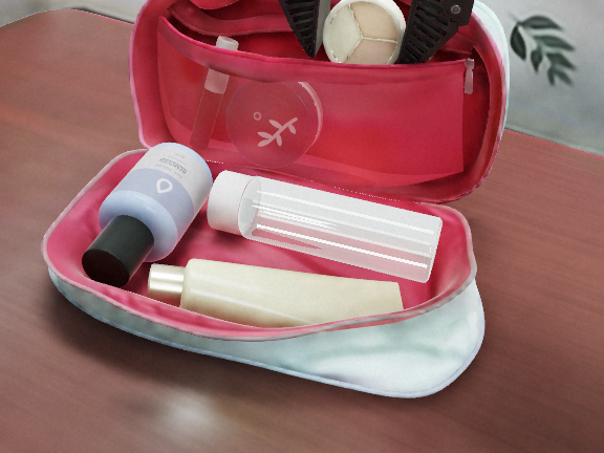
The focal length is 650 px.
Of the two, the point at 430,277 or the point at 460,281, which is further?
the point at 430,277

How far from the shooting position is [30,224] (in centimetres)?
39.3

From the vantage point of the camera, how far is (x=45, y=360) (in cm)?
31.3

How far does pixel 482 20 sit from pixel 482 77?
32 millimetres

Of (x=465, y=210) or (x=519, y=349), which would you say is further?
(x=465, y=210)

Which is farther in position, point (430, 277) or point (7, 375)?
point (430, 277)

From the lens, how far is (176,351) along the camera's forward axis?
1.056ft

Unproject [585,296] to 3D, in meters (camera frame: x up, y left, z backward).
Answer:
(-0.039, -0.160, -0.371)

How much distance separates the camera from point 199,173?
1.239ft

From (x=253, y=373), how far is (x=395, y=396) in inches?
2.69

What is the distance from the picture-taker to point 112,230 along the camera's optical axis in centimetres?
33.1

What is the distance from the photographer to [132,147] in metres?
0.468

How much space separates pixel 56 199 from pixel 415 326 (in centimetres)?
24.5

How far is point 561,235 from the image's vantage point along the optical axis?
0.415 m

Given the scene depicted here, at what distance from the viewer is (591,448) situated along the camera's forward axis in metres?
0.292

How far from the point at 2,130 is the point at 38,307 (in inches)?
7.66

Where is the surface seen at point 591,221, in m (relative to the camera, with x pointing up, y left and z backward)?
(0.003, -0.189, -0.428)
